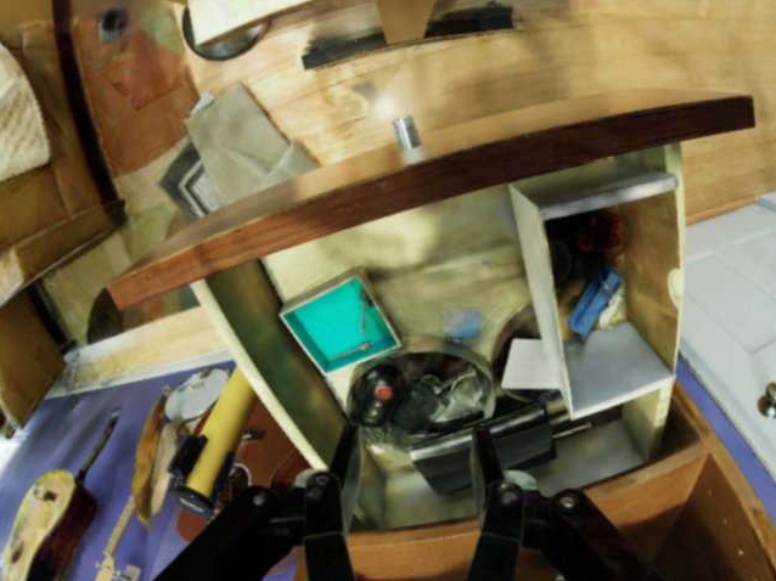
Is the blue paper note near x=461, y=326 small enough across to fit a 2 centimeters opening?
No
need distance the small teal box near x=329, y=317 to the blue paper note near x=461, y=326
(in cm) Leave out the unit.
10.6
